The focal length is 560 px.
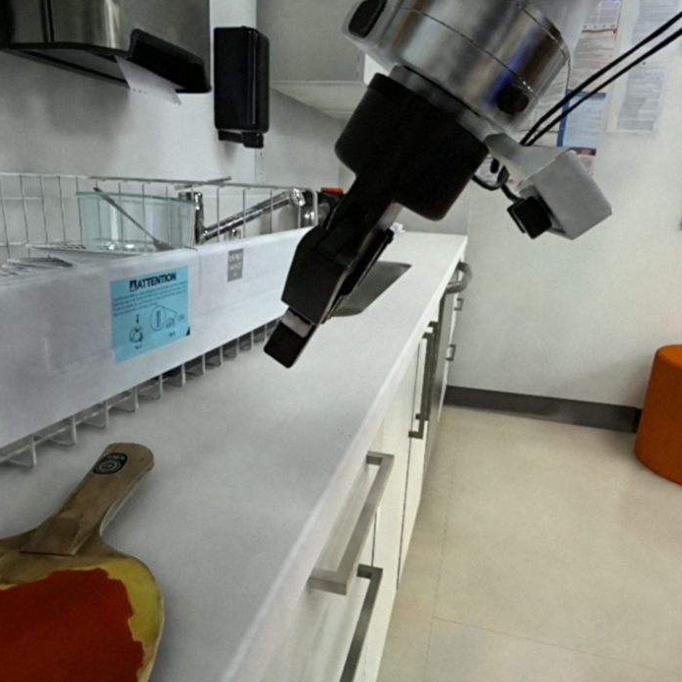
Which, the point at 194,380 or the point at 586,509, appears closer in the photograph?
the point at 194,380

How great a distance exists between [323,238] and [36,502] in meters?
0.240

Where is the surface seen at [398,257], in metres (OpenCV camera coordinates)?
(0.168, -0.246, 1.645)

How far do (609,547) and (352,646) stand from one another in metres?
1.477

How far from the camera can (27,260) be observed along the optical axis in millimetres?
682

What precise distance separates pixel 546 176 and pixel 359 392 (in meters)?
0.335

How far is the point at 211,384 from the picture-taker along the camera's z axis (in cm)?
55.1

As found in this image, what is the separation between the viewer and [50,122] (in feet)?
3.028

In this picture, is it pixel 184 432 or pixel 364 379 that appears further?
pixel 364 379

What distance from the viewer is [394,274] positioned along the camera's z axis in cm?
154.6

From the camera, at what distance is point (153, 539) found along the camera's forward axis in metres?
0.309

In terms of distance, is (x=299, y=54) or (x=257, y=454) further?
(x=299, y=54)

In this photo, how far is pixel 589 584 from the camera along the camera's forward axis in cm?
157.9

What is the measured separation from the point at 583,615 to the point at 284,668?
1.342 m

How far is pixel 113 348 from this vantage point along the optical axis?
0.413 meters

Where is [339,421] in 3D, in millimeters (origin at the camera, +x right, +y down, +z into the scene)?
(-2, 70, 480)

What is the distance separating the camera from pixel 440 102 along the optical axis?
277 mm
